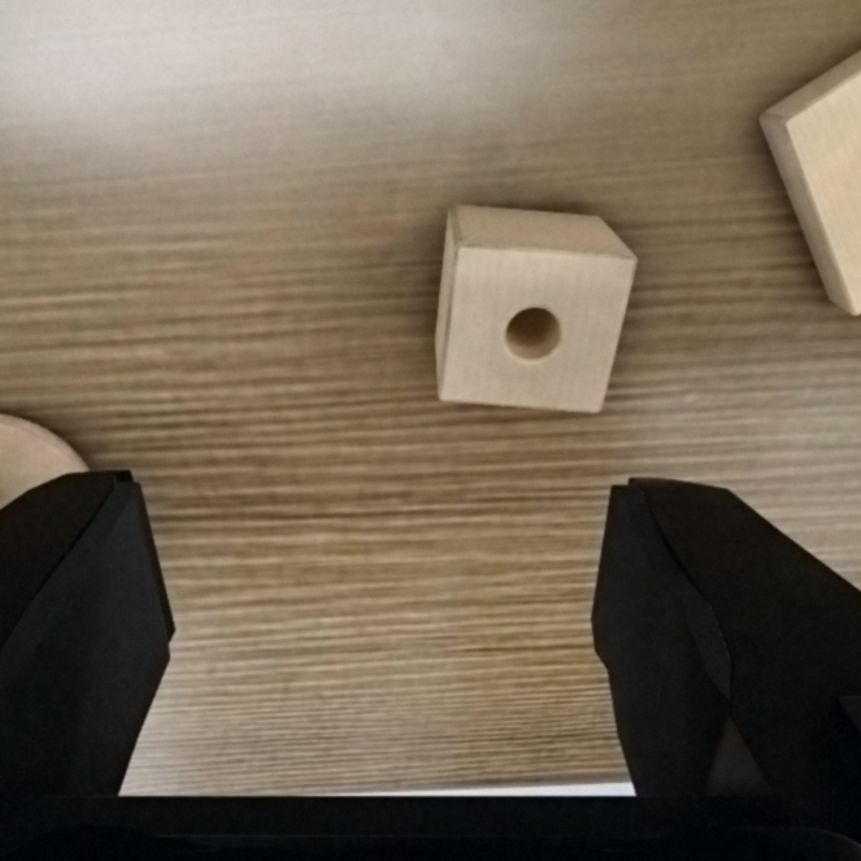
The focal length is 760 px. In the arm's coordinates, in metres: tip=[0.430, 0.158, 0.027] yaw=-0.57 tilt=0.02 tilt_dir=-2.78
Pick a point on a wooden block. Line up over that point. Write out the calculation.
Wooden block: at (533, 312)
Where the gripper would land: (398, 303)
Gap right in the image ≈ 0.028 m
Gap up in the image ≈ 0.001 m
Image right, in the arm's axes = (cos(yaw), sin(yaw)) = (cos(-0.57), sin(-0.57)) = (0.842, -0.540)
Image up, in the arm's axes = (-sin(yaw), cos(yaw)) = (0.540, 0.842)
Move = gap right × image right + gap up × image up = 0.028 × (0.842, -0.540) + 0.001 × (0.540, 0.842) = (0.024, -0.014) m
Goal = tip + move = (0.430, 0.158) + (0.024, -0.014) = (0.454, 0.144) m
Length of the move = √(0.024² + (-0.014)²) = 0.028 m
Lined up before moving (within 0.02 m)? 0.028 ≥ 0.02, so no
